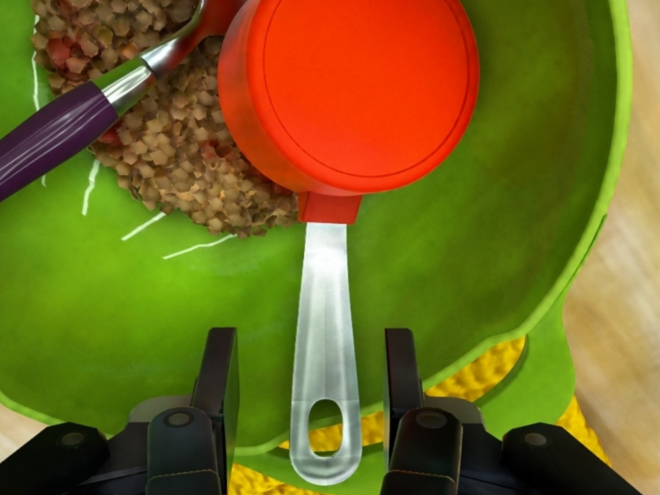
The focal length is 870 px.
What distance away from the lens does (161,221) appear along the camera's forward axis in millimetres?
275

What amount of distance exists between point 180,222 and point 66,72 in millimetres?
57

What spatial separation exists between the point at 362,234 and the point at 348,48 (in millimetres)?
76

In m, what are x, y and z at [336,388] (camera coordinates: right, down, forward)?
(0.002, 0.038, 0.232)

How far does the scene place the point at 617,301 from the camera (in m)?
0.32

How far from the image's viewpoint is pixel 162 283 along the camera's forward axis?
0.887 feet

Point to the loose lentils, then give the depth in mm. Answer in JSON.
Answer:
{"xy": [221, 173], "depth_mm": 266}

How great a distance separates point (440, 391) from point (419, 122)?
135 millimetres

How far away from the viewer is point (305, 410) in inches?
8.98

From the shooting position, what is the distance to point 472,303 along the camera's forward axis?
0.763 ft

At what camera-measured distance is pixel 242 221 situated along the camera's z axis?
0.898ft

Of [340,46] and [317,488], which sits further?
[317,488]

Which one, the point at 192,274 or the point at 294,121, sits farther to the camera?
the point at 192,274

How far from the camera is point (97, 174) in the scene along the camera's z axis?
0.27m

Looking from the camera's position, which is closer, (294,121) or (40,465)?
(40,465)

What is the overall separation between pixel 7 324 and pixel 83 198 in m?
0.05

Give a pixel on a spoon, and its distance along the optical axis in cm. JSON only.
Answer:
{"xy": [57, 125], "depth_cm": 21.1}

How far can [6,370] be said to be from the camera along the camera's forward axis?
0.23 metres

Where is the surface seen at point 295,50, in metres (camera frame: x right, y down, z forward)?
(-0.008, -0.046, 0.202)
